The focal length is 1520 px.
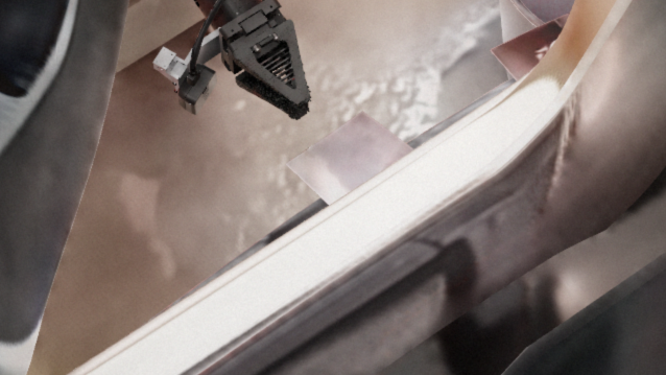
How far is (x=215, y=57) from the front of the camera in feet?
6.514

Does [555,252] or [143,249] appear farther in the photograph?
[143,249]

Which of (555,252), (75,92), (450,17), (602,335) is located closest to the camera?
(602,335)

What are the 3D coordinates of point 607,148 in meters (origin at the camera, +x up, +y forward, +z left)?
(0.031, 1.198, -0.217)

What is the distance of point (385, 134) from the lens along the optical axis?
4.894 ft

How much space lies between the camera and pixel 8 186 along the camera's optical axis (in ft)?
3.513

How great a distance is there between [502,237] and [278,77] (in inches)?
13.79

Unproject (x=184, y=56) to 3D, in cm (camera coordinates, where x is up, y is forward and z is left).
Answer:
(17.1, 198.8, 19.5)

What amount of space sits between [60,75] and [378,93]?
2.851 ft

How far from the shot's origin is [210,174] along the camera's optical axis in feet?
6.294

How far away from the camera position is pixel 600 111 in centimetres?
118.9

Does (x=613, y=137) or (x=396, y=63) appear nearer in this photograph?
(x=613, y=137)

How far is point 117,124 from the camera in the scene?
195.3 cm

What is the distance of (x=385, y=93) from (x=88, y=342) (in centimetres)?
49.1

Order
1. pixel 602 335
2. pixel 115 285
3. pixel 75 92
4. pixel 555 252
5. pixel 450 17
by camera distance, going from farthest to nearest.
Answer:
pixel 450 17, pixel 115 285, pixel 555 252, pixel 75 92, pixel 602 335

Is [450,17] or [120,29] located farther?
[450,17]

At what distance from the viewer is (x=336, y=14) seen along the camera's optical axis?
200.3 cm

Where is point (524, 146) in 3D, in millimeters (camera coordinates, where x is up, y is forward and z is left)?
(34, 1270, -161)

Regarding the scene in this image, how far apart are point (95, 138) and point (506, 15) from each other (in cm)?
66.0

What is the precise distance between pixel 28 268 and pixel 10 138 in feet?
0.424

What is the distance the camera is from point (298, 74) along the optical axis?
1.482m

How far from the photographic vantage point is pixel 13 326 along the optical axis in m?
1.124

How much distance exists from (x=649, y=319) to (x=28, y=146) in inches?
18.30
